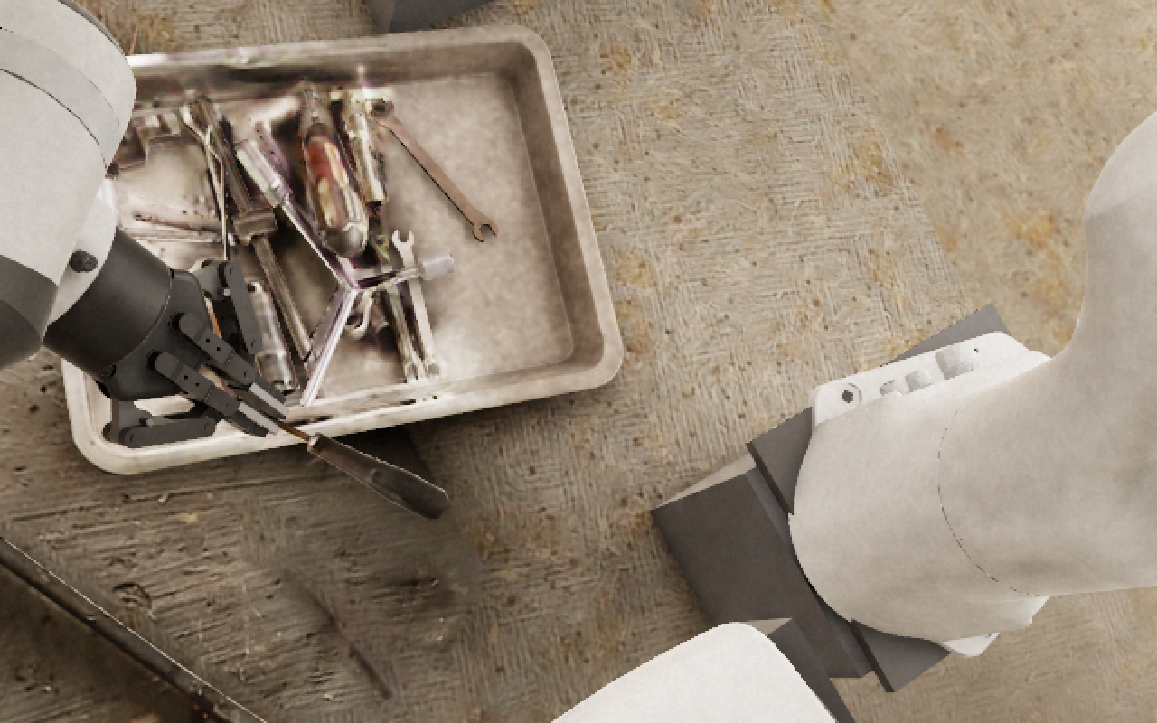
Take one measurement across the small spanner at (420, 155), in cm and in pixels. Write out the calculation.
True size ~ 11.6 cm
Edge pixels: (383, 113), (483, 225)
Size in the image = sqrt((483 - 383)**2 + (225 - 113)**2) = 150 px
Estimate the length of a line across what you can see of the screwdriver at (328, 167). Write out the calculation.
True size ~ 13.6 cm
Edge pixels: (307, 88), (352, 258)
Size in the image = sqrt((352 - 307)**2 + (258 - 88)**2) = 176 px
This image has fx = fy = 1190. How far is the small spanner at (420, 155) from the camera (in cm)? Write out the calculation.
Distance from the camera = focal length * true size / size in the image = 1190 * 11.6 / 150 = 92.0 cm
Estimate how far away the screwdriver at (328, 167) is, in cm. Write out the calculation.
Distance from the camera = focal length * true size / size in the image = 1190 * 13.6 / 176 = 92.0 cm
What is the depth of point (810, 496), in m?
0.70
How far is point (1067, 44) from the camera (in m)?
1.12
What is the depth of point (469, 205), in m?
0.92
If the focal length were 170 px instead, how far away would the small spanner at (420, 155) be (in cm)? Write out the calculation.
Distance from the camera = focal length * true size / size in the image = 170 * 11.6 / 150 = 13.1 cm
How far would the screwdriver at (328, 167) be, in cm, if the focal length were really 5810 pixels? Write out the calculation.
Distance from the camera = focal length * true size / size in the image = 5810 * 13.6 / 176 = 449.0 cm
